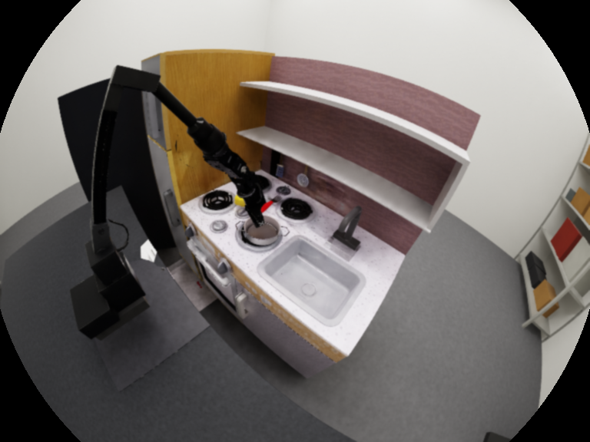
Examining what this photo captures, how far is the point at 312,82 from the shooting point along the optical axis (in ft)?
1.79

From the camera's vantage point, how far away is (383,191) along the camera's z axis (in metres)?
0.49

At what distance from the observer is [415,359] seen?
0.78 meters

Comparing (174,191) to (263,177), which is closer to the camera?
(174,191)

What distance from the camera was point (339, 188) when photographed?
67.4 centimetres

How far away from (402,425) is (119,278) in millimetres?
1129

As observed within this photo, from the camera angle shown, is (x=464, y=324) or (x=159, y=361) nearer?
(x=159, y=361)

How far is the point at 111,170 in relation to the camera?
2.216 ft

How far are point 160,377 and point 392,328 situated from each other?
1024 mm

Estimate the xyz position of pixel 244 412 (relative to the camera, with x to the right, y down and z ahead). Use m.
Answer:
(-0.089, 0.340, 0.260)

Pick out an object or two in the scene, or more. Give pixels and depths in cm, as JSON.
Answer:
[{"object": "silver pot", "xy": [266, 236], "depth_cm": 57.8}, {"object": "panel", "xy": [167, 183], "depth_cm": 61.6}]

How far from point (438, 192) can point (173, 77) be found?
29.58 inches

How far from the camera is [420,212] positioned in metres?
0.45

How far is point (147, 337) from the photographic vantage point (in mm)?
319

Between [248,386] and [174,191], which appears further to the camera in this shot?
[174,191]

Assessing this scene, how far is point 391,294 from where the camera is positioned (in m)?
1.07

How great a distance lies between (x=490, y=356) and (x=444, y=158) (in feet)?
4.48

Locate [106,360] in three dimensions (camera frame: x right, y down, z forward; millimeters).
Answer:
(-393, 291, 245)
